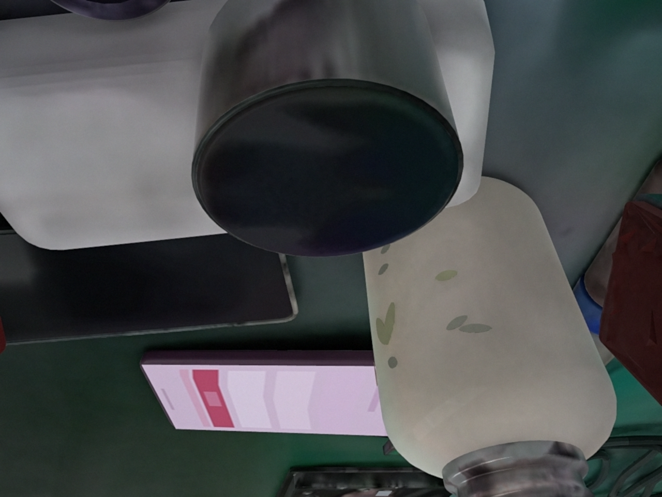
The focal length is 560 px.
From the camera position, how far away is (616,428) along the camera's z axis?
423 millimetres

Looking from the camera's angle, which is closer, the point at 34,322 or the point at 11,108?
the point at 11,108

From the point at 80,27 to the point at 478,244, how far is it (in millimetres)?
133

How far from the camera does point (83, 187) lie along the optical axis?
16.2 cm

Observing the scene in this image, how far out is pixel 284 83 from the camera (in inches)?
3.97

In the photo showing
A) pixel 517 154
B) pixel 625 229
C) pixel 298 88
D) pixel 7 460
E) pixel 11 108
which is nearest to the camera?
pixel 625 229

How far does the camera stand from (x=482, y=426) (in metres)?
0.160

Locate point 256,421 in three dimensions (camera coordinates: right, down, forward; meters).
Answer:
(-0.043, 0.099, 0.324)

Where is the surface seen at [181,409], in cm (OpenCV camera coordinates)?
(-8.4, 9.1, 31.9)

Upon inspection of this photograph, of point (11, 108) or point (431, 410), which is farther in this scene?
point (431, 410)

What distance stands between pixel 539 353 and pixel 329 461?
1.015ft

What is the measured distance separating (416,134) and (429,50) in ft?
0.076

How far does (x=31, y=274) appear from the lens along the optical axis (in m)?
0.226

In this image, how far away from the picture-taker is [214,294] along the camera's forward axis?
244 millimetres

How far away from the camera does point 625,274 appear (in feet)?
0.248

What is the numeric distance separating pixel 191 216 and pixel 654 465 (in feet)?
1.642

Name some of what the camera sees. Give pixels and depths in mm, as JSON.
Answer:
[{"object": "cylinder", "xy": [317, 105], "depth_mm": 101}, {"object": "dark grey cord", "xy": [630, 469], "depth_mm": 468}, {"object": "pink phone", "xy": [337, 404], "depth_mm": 305}]

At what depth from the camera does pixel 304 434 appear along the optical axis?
390mm
